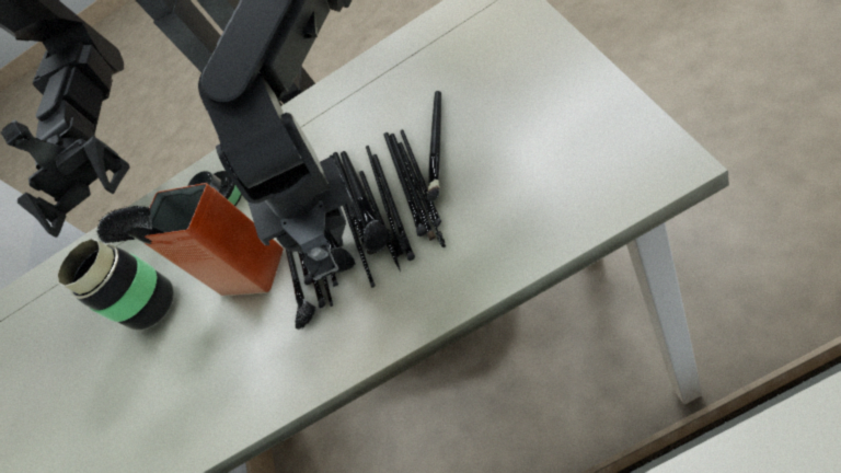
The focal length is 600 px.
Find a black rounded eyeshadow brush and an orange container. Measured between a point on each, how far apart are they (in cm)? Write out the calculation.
Black rounded eyeshadow brush: pixel (419, 231), depth ≈ 67.0 cm
Orange container: pixel (227, 233), depth ≈ 67.3 cm
Difference in the image plane ≈ 21.6 cm
Depth difference = 67.3 - 67.0 = 0.3 cm
Total distance = √(difference in the image plane² + depth difference²) = √(21.6² + 0.3²) = 21.6 cm
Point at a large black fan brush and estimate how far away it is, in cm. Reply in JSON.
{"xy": [139, 225], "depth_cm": 64.1}
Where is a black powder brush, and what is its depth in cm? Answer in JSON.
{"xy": [380, 233], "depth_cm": 67.5}
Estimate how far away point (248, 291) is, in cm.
73.7
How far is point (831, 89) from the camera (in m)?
1.376
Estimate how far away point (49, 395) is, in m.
0.805
